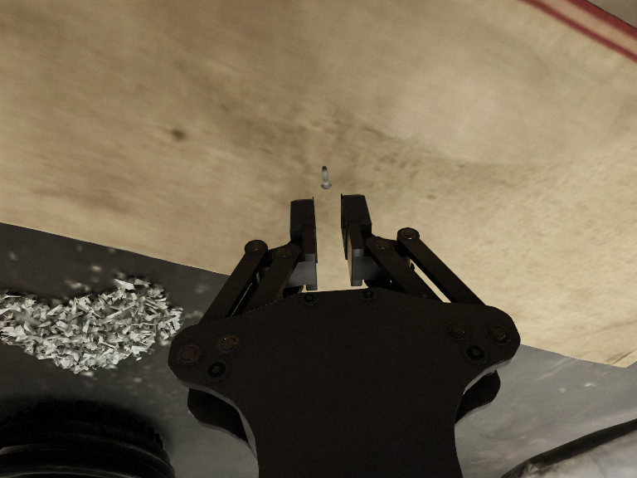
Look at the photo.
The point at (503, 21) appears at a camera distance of 14.6 cm.
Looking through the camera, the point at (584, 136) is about 17.7 cm away.
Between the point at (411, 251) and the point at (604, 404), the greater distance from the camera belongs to the point at (604, 404).
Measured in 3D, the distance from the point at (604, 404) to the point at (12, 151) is 39.7 cm.
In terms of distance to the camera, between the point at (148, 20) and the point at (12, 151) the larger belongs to the point at (12, 151).
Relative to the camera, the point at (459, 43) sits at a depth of 15.0 cm.
